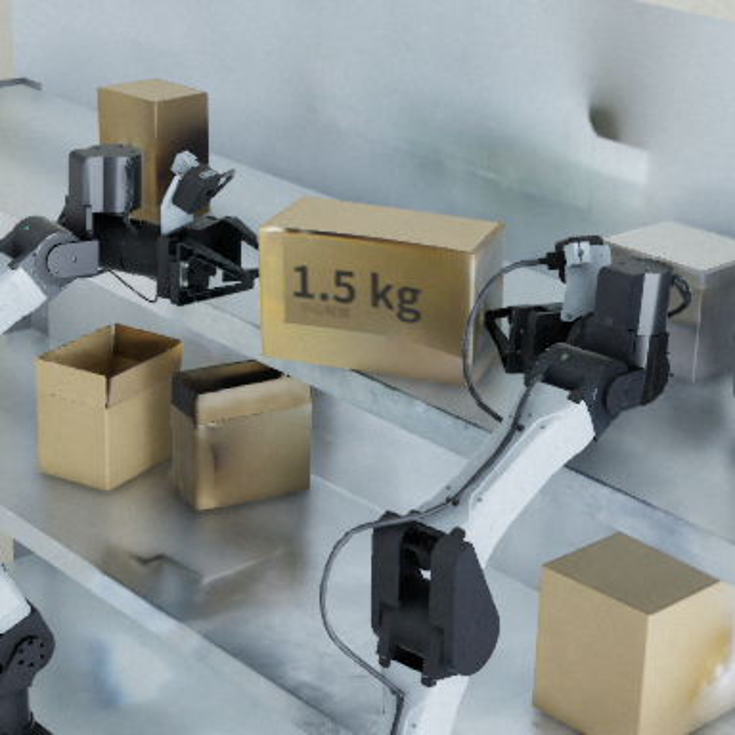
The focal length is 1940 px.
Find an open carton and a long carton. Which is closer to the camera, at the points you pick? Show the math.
Open carton: at (121, 391), depth ≈ 254.8 cm
Long carton: at (408, 276), depth ≈ 186.0 cm
Comparison: 186.0 < 254.8
Answer: long carton
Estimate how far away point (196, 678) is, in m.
2.922
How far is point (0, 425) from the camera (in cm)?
276.5
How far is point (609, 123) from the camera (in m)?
2.134
